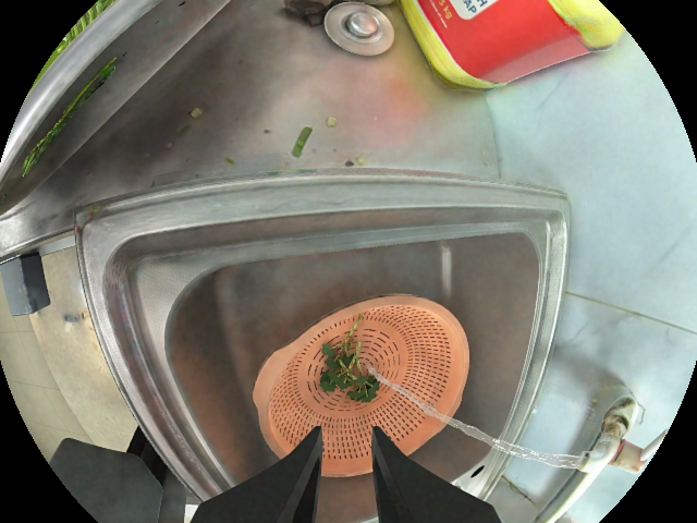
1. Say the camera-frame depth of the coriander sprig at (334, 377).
316 millimetres
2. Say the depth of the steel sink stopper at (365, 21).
187 millimetres
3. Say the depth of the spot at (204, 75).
173 millimetres
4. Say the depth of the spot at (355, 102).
227 millimetres
